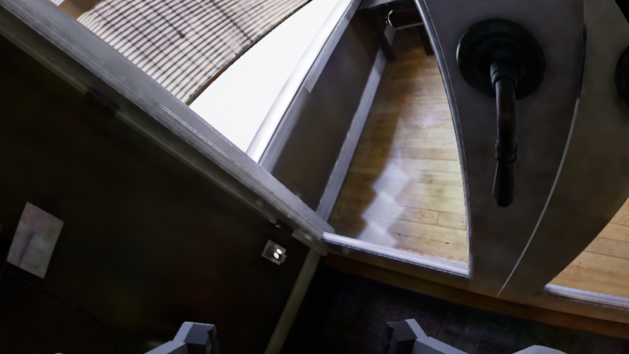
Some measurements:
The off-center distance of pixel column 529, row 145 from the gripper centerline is 0.213 m to the right.
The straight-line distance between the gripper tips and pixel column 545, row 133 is 0.248 m.
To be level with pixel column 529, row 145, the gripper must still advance 0.077 m.
